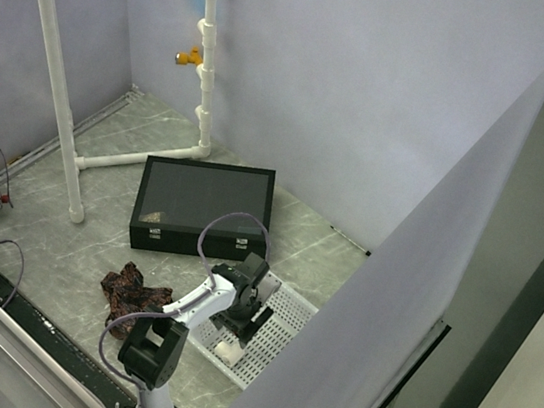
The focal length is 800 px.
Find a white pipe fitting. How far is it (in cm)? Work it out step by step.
Location: (229, 356)
Endpoints: (220, 342), (238, 359)
Apparent span = sqrt((238 - 220)^2 + (359 - 342)^2) = 25 px
Actual span: about 5.9 cm
Distance = focal length * actual span / apparent span = 800 * 5.9 / 25 = 188.8 cm
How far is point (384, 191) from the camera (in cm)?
198.7
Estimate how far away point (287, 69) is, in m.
1.98
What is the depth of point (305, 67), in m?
1.93
